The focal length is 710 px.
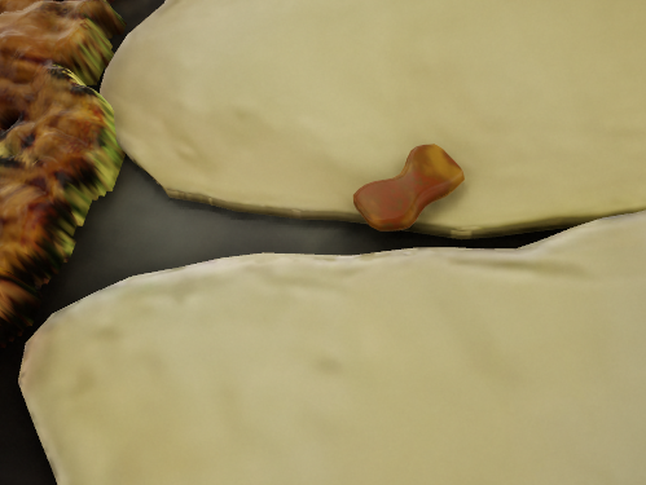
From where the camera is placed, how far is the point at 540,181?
8.26 inches

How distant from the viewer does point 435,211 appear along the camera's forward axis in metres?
0.21

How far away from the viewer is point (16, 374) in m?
0.21

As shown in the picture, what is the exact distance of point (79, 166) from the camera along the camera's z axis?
228 mm

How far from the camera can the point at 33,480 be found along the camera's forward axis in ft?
0.64

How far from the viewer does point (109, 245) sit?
0.747 ft

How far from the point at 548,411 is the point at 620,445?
0.02m

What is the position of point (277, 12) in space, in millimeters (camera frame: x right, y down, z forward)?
(-17, -85, 260)

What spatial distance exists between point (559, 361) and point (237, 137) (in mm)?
121

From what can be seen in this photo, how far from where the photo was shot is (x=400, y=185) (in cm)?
20.8

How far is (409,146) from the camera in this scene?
0.22 m

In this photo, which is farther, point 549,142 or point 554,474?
point 549,142

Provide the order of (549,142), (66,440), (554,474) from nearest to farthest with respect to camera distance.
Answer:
(554,474)
(66,440)
(549,142)

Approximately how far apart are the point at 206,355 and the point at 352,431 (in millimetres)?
46

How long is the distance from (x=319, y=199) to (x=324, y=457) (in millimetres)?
78

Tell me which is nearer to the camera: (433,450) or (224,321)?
(433,450)

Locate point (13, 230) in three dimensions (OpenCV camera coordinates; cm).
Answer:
(-9.4, -0.4, 21.3)
